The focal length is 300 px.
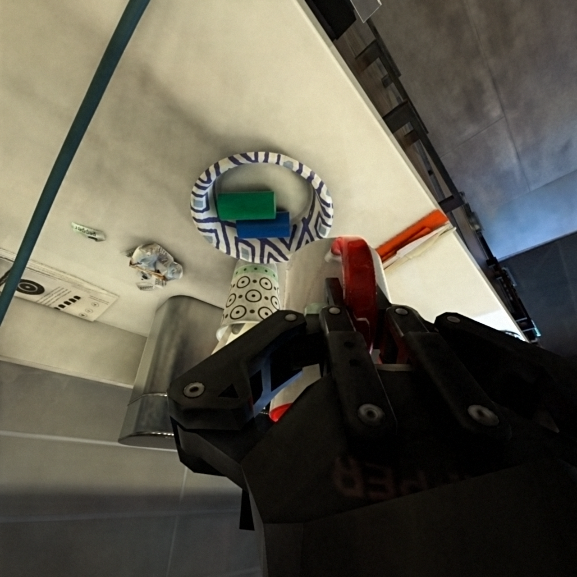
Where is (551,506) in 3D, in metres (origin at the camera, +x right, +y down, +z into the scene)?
(0.030, 0.025, 0.034)

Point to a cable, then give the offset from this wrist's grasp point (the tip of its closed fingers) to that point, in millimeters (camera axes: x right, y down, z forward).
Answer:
(91, 104), offset (-167, -129, 36)

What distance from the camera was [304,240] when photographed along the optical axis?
357 mm

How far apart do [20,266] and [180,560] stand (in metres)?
0.598

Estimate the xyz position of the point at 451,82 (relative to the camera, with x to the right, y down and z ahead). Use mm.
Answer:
(548, -692, 1005)

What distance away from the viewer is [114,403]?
1.872 ft

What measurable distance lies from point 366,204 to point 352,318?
0.252 metres

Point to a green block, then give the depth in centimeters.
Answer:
(229, 203), 31.5 centimeters

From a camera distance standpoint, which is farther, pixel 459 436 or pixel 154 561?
pixel 154 561

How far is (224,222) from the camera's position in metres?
0.354

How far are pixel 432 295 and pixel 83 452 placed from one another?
2.135 feet

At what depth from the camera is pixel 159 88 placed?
9.81 inches

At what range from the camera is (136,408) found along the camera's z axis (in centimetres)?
42.1

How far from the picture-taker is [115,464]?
1.753 ft

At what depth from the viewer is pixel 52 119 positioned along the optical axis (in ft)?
0.886

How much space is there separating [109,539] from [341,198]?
642 mm

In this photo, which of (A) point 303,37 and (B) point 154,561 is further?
(B) point 154,561

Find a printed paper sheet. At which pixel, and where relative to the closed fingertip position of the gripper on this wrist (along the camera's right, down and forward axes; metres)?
(74, 292), offset (-0.387, 0.003, 0.326)

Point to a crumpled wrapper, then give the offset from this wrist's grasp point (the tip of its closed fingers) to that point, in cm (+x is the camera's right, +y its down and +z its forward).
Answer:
(167, 272), offset (-19.7, -2.6, 23.7)

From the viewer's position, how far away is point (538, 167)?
1.264m

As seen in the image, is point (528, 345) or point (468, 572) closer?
point (468, 572)
